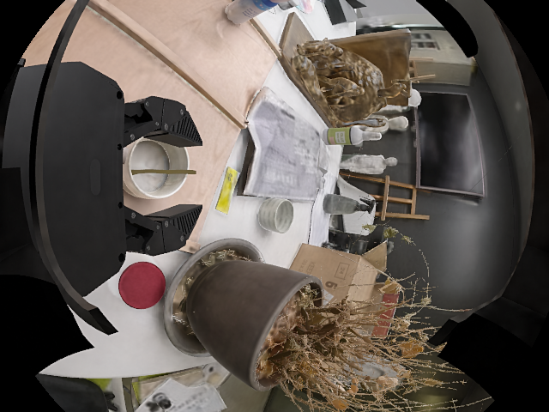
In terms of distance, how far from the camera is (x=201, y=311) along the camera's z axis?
10.93 inches

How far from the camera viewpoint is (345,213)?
0.765 metres

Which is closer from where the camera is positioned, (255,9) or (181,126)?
(181,126)

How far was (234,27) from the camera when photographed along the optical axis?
13.12 inches

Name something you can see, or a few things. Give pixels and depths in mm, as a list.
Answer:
- dark grey pot [255,301]: 249 mm
- thin stick [182,172]: 237 mm
- red round coaster [140,293]: 262 mm
- bronze sculpture [324,74]: 553 mm
- grey printed paper sheets [282,160]: 515 mm

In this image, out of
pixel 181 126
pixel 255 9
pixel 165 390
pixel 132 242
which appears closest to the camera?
pixel 132 242

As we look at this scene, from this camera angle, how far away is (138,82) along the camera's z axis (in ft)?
0.721

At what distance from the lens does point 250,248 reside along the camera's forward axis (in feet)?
1.374

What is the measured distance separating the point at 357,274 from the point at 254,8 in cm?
72.9

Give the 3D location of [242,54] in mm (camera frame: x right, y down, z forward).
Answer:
(-74, -348, 371)

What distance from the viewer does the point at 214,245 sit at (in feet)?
1.121

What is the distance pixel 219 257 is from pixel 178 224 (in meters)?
0.268

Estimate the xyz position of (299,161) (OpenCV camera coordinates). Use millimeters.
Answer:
(77, -134, 603)

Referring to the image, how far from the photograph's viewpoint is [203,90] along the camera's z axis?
1.000ft

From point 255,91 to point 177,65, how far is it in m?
0.210

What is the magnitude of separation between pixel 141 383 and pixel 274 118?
1.020 m

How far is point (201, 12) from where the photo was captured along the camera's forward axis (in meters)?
0.259

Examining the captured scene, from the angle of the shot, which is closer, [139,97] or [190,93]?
[139,97]
